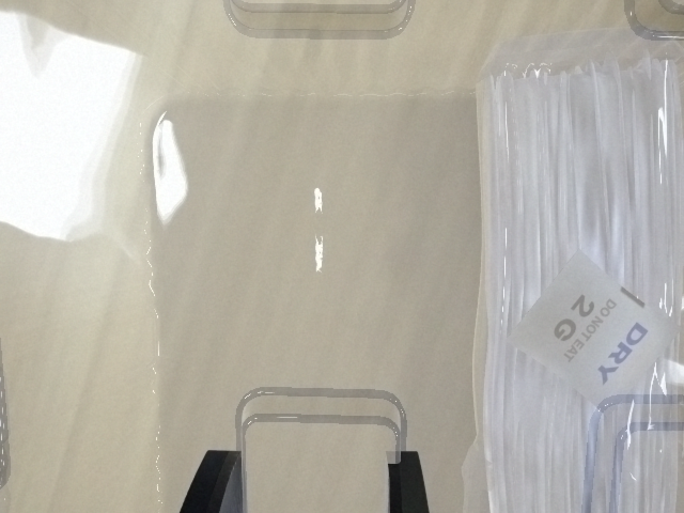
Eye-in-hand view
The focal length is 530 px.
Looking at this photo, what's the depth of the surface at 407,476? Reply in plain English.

0.107 metres, roughly.

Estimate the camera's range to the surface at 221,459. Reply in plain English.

0.112 metres.

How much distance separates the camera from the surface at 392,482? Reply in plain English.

I'd say 0.104 metres.

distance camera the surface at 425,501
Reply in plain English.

The depth is 0.098 metres.

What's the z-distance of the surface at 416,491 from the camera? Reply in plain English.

Around 0.102 metres.

